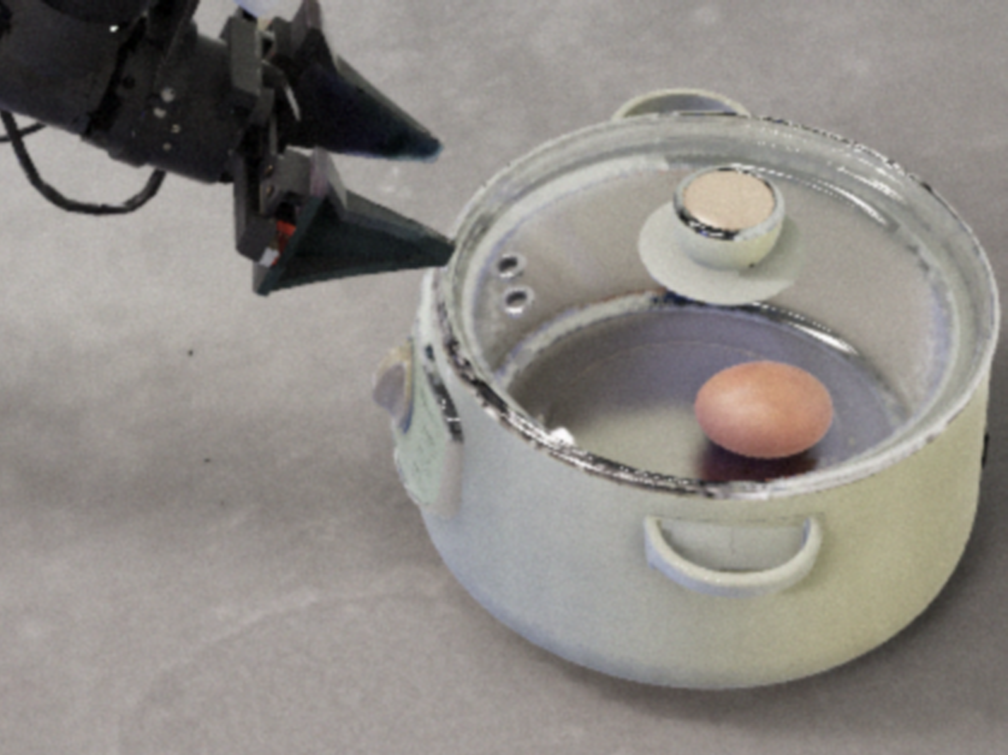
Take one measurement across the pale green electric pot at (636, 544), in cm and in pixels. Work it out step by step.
Real size ≈ 24.9 cm
Edges: (392, 447), (961, 554)
Apparent size = √((961 - 392)² + (554 - 447)²) = 579 px
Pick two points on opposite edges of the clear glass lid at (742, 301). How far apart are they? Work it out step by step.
Real size ≈ 23.7 cm
Edges: (438, 301), (997, 301)
Apparent size = 997 - 438 = 559 px
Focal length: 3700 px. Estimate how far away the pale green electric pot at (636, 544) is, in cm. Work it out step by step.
Distance = focal length × real size / apparent size = 3700 × 24.9 / 579 = 159.1 cm
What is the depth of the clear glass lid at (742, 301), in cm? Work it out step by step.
Distance = focal length × real size / apparent size = 3700 × 23.7 / 559 = 156.9 cm
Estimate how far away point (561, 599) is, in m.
1.57
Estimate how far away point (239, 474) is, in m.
1.70
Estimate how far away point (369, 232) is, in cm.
150.5
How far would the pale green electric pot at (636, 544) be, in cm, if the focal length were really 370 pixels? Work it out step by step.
Distance = focal length × real size / apparent size = 370 × 24.9 / 579 = 15.9 cm
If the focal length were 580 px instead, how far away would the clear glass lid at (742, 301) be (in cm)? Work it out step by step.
Distance = focal length × real size / apparent size = 580 × 23.7 / 559 = 24.6 cm
